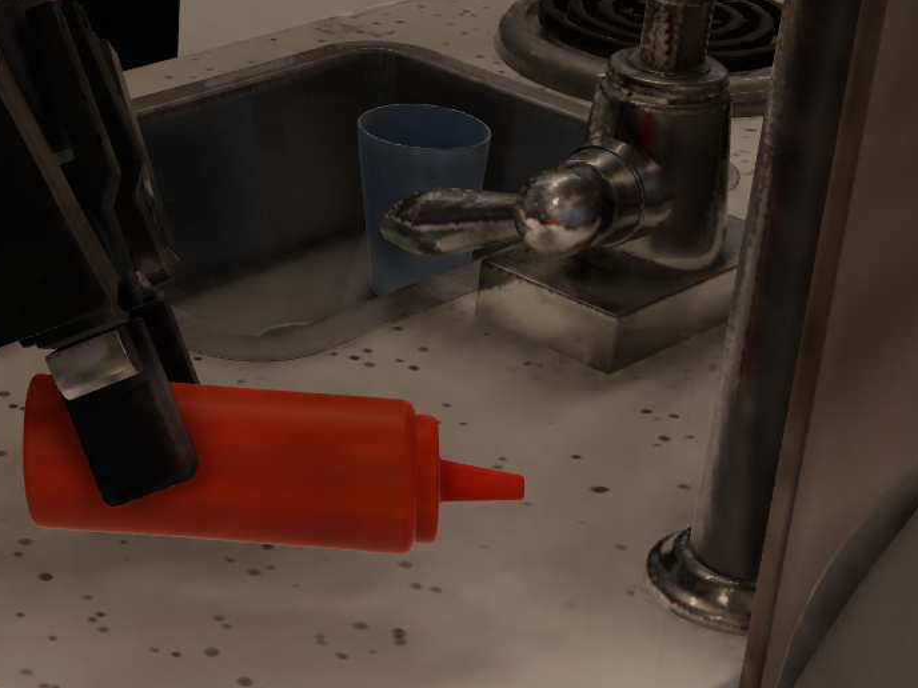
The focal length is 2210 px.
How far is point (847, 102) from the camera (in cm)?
42.8
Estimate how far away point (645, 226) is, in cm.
62.7
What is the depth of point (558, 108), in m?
0.808
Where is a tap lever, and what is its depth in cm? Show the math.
Position in the image: (597, 179)
Endpoints: (400, 247), (637, 187)
Apparent size = √((637 − 400)² + (247 − 187)²) = 244 px
Real size ≈ 7.2 cm
Distance from the camera = focal length × real size / apparent size = 2210 × 7.2 / 244 = 65.2 cm
